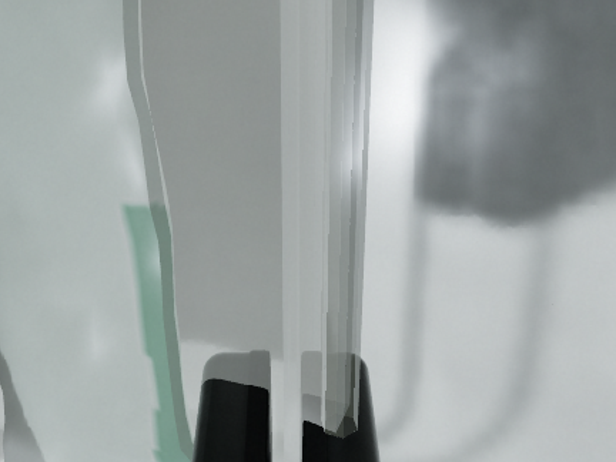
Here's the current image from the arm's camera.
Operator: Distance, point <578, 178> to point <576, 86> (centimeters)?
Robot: 1.2 cm
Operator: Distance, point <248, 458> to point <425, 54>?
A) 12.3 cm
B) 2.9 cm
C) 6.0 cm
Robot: C
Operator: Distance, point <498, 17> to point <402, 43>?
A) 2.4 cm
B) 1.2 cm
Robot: B
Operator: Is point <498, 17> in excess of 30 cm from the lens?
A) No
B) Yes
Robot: A
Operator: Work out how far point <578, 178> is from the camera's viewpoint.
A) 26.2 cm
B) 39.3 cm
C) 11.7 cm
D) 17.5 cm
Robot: C
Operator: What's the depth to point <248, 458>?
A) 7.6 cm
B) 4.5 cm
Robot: A
